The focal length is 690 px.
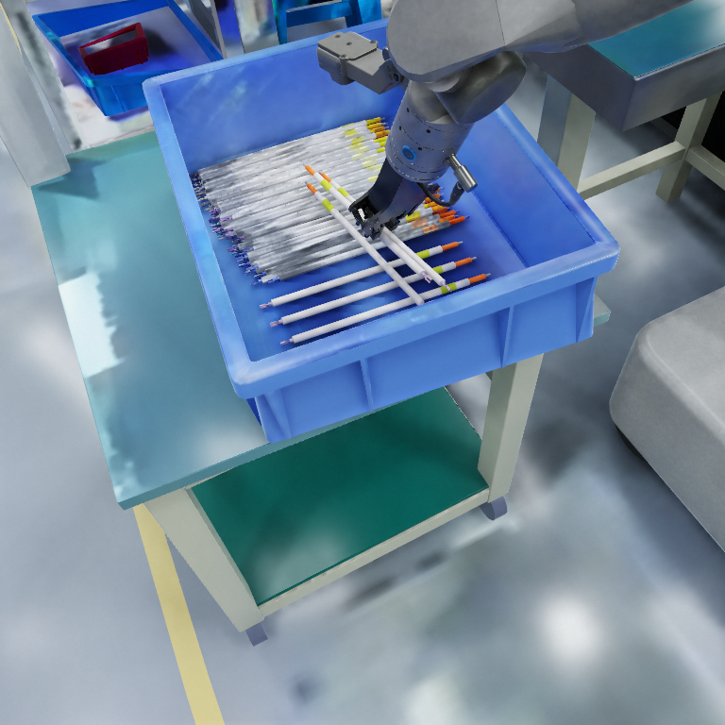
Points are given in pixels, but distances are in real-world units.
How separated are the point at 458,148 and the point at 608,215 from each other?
116.1 cm

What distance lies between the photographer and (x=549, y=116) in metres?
0.732

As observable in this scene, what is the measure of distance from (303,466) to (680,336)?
2.020 feet

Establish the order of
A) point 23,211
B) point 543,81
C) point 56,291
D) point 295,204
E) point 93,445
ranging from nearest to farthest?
point 295,204 < point 93,445 < point 56,291 < point 23,211 < point 543,81

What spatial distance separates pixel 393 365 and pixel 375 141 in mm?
376

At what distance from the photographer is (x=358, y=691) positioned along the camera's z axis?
1.022 m

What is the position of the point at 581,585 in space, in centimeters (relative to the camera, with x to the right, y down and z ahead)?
(34.6, 35.3, 109.3)

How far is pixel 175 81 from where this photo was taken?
0.759 meters

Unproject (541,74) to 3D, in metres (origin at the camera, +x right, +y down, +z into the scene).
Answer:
(0.497, -0.801, 1.920)

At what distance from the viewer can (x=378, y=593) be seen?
1.105 meters

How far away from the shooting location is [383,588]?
1.109 metres

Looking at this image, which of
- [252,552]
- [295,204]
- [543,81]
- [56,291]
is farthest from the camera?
[543,81]

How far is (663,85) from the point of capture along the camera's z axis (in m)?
0.527

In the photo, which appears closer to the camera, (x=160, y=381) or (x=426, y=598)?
(x=160, y=381)

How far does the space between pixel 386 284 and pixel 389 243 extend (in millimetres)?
44

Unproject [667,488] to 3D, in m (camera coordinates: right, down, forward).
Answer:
(0.522, 0.215, 1.180)

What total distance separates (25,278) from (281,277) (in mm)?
1081

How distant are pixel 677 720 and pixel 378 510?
511 millimetres

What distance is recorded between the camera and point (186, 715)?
1.018m

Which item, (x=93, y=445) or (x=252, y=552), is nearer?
(x=252, y=552)

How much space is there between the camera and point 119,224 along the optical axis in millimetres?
815

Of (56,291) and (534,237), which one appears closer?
(534,237)

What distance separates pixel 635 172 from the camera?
1448 millimetres
